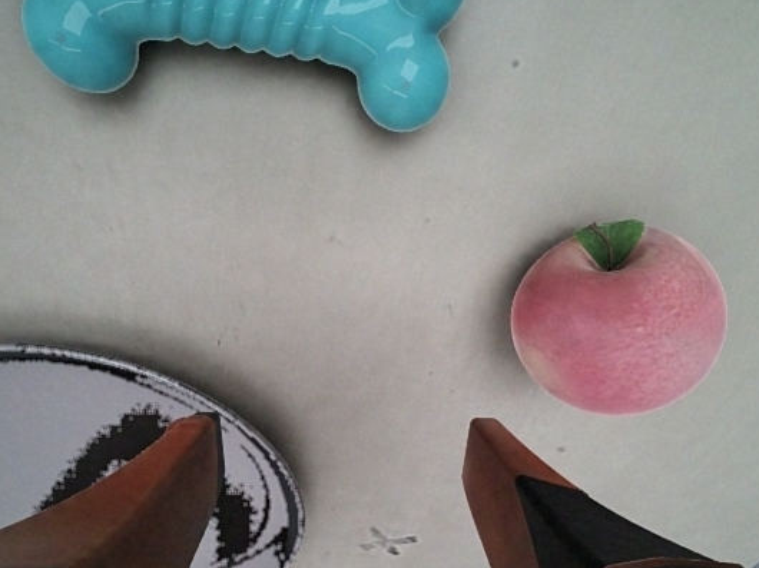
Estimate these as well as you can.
To line the gripper up with the spot at (289, 98), it needs to move two centimetres left.
The spot at (289, 98) lies at roughly sixteen centimetres from the camera.
In the wrist camera image, the vertical offset of the spot at (33, 173) from the gripper's pointing line is seven centimetres up.
The gap between the jaw tips and the spot at (427, 76) is about eleven centimetres.
Compared with the jaws, the spot at (33, 173) is off to the left.
In the gripper's frame, the spot at (289, 98) sits relative to its pointing line, up or down, at nine centimetres up.
